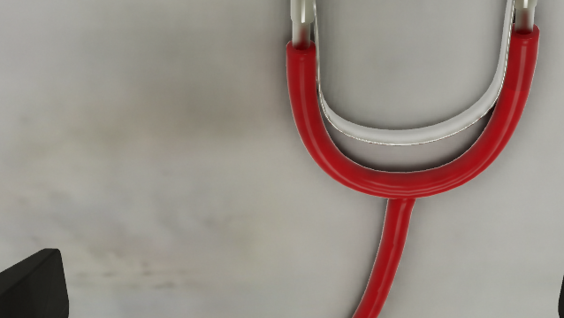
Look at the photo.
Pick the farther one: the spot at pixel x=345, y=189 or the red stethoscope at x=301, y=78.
The spot at pixel x=345, y=189
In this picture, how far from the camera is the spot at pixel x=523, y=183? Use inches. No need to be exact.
11 in
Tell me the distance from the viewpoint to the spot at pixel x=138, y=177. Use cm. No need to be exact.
27 cm
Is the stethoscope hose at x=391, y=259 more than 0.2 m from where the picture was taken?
Yes
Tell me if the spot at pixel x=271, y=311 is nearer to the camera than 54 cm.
Yes
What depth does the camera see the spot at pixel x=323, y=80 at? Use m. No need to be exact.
0.24 m
